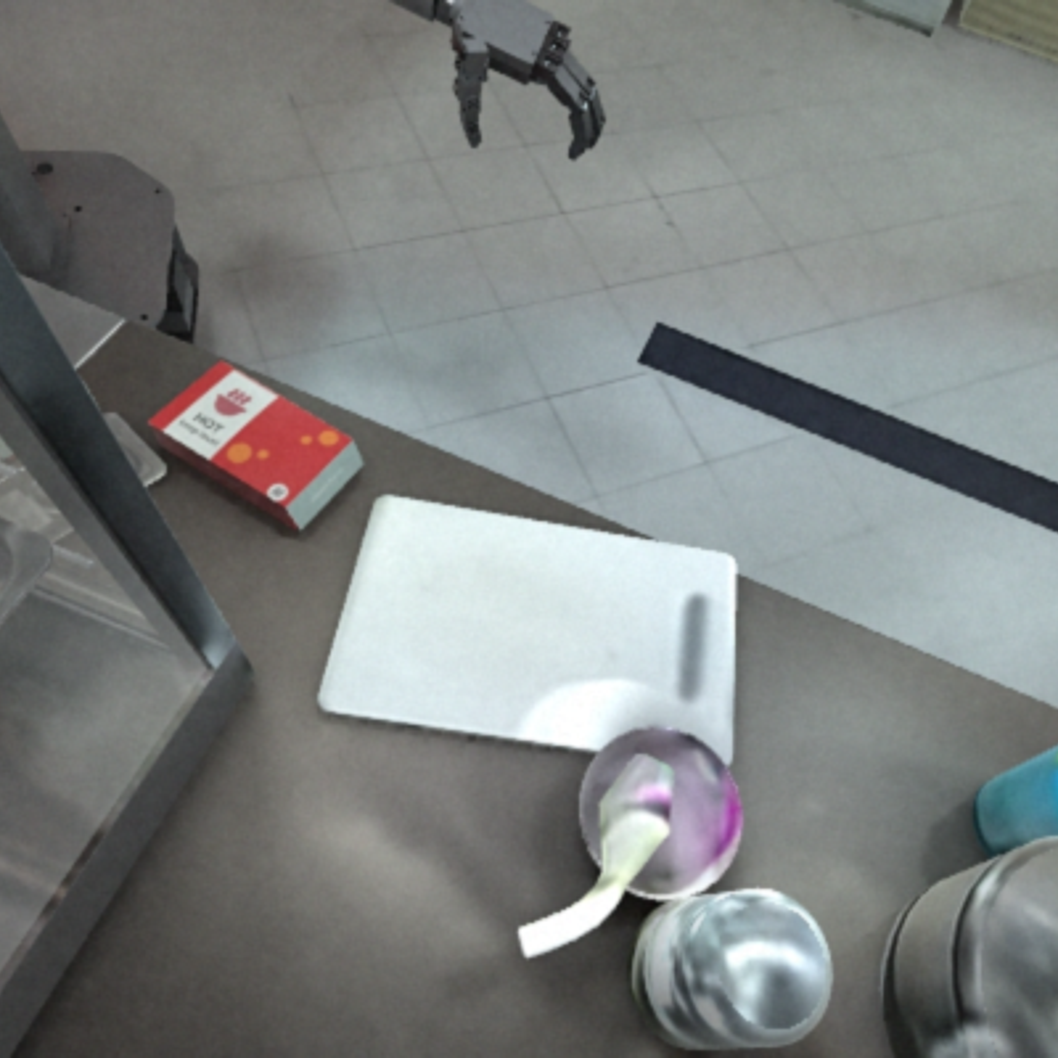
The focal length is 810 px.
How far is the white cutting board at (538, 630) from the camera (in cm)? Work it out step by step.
Physical size ≈ 41.3 cm
Endpoints: (344, 603), (734, 659)
Size in pixels = √((734 − 344)² + (659 − 603)²) = 394 px
Distance from the camera = focal length × physical size ÷ size in pixels = 810 × 41.3 ÷ 394 = 84.9 cm
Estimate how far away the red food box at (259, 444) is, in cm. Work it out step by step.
Physical size ≈ 19.3 cm
Endpoints: (179, 395), (335, 491)
Size in pixels = √((335 − 179)² + (491 − 395)²) = 183 px
Distance from the camera = focal length × physical size ÷ size in pixels = 810 × 19.3 ÷ 183 = 85.4 cm
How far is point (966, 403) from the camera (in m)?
2.237
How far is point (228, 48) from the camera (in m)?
2.444
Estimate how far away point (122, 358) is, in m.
0.944
